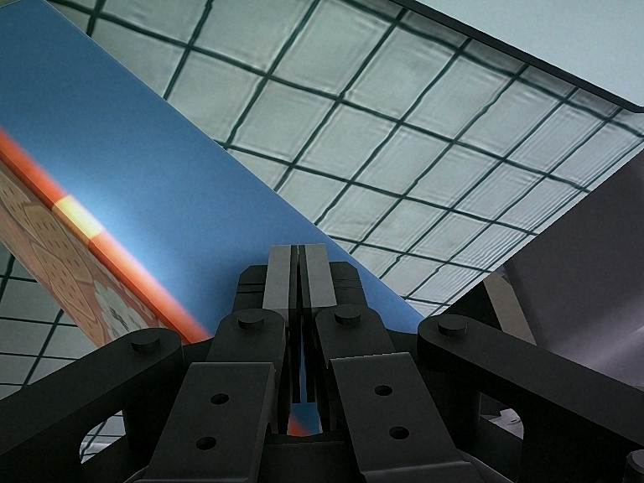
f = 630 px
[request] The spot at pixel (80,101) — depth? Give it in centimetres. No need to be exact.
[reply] 20 cm
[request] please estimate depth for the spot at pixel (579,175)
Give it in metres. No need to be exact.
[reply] 0.39 m
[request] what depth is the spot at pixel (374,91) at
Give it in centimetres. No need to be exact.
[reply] 30 cm
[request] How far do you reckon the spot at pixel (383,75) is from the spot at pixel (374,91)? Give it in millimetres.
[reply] 10 mm
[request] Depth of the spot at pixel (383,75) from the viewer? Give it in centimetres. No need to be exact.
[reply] 30 cm
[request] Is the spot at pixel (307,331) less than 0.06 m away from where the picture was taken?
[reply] No
